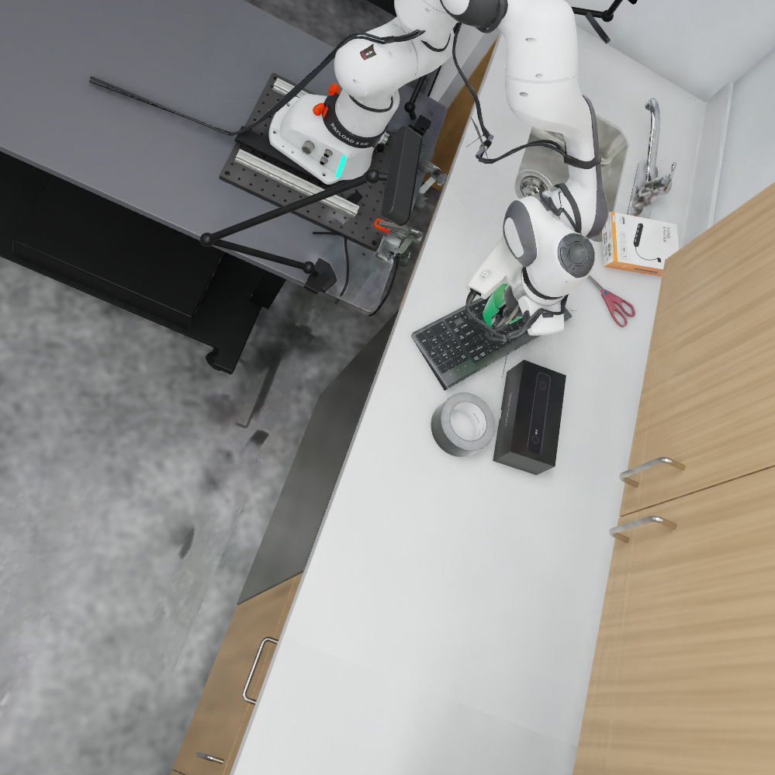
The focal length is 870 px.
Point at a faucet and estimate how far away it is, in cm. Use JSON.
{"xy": [653, 138], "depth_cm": 212.5}
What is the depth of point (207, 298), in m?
2.444
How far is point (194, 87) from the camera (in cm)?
182.9
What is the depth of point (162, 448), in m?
2.328
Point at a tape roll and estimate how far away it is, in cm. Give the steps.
Pixel: (443, 432)
Edges: (436, 442), (489, 407)
Apparent size = √((489 - 436)² + (442 - 407)²) = 64 px
Physical size ≈ 12.6 cm
Depth = focal length · physical size / apparent size = 870 · 12.6 / 64 = 171.3 cm
